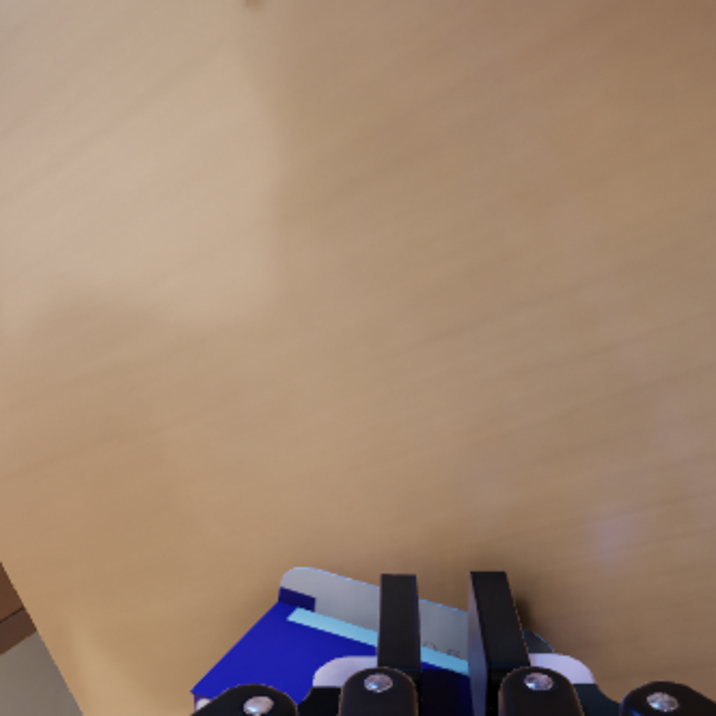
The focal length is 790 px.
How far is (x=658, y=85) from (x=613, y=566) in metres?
0.090

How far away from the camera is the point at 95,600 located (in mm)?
228

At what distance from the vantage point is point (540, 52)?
0.141 metres

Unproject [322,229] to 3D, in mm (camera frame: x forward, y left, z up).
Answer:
(167, 7, 25)

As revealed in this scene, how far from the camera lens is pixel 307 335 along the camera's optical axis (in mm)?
175

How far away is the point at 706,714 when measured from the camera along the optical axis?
0.111 meters

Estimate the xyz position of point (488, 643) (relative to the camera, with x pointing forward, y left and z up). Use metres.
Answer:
(0.137, -0.024, -0.052)

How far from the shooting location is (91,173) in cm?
19.0

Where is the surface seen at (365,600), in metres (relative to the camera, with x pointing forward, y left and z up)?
(0.182, -0.002, -0.058)

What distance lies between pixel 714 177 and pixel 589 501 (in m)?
0.064

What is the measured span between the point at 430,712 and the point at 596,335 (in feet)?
0.276

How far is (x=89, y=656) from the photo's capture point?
0.236 metres

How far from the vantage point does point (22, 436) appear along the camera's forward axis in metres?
0.224

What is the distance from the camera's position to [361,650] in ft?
0.582

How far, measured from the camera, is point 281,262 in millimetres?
173
